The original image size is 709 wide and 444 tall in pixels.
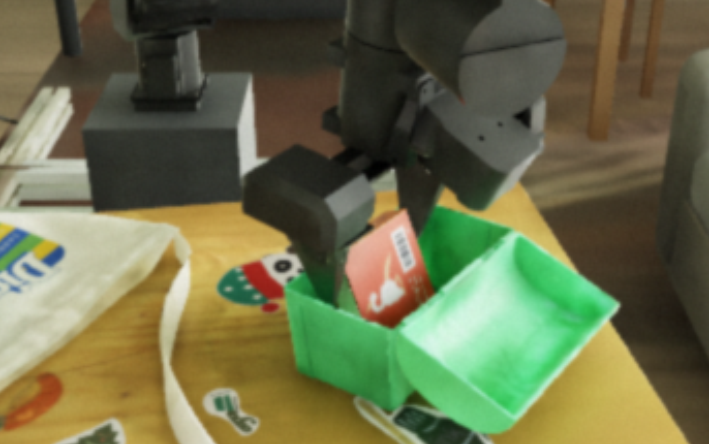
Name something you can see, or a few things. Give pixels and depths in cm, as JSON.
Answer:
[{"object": "green box", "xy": [532, 302], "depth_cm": 65.2}]

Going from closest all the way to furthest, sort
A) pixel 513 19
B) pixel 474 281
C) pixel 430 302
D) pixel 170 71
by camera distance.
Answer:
1. pixel 513 19
2. pixel 430 302
3. pixel 474 281
4. pixel 170 71

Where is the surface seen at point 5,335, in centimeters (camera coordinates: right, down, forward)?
(-21.6, 7.0, 65.8)

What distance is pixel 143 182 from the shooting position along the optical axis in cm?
98.3

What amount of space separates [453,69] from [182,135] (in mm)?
534

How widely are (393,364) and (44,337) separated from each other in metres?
0.224

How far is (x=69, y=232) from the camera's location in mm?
775

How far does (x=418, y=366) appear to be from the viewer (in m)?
0.564

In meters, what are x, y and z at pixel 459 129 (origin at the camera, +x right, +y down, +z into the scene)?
(0.054, -0.048, 0.545)

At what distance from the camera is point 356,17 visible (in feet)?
1.775

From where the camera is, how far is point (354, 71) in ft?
1.822

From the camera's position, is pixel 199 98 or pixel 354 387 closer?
pixel 354 387

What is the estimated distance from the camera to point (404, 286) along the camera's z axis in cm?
65.2

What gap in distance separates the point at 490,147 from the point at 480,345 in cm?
12.9

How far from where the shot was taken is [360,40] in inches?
21.41

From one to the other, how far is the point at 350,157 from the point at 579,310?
0.186m

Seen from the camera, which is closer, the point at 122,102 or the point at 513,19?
the point at 513,19

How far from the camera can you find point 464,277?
609 mm
